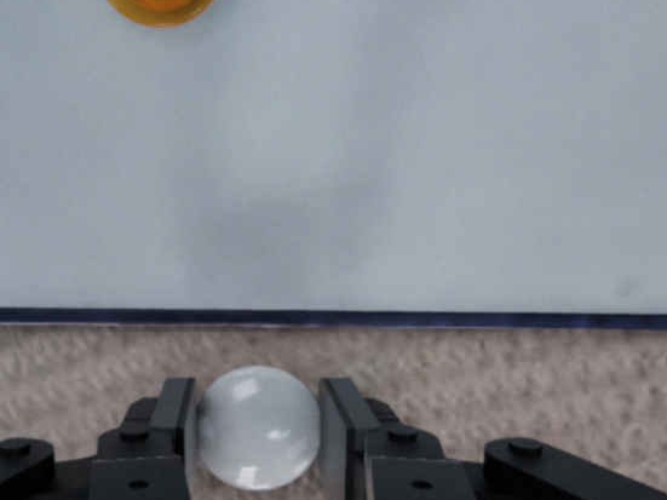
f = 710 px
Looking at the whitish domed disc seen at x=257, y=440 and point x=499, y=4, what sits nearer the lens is the whitish domed disc seen at x=257, y=440.
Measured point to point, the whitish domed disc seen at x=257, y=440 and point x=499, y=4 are 12 centimetres apart.
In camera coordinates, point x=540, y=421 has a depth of 20 centimetres.
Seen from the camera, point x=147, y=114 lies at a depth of 17 centimetres.
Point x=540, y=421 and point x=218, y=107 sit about 12 centimetres from each other.
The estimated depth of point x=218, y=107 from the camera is 17 centimetres.
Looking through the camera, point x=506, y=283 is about 19 centimetres away.
